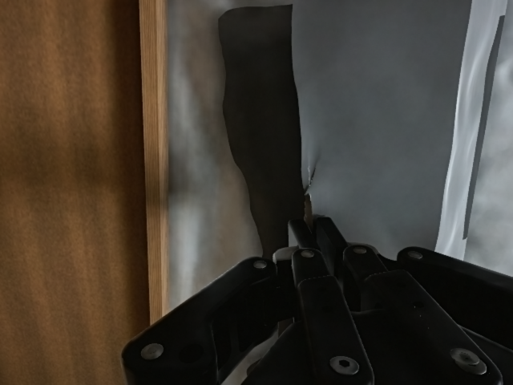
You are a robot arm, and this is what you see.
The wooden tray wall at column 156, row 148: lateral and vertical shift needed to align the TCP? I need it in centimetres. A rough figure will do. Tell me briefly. Slide 8 centimetres to the left and 4 centimetres up.
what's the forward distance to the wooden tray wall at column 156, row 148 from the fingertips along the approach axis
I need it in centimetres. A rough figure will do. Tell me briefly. 3 centimetres.
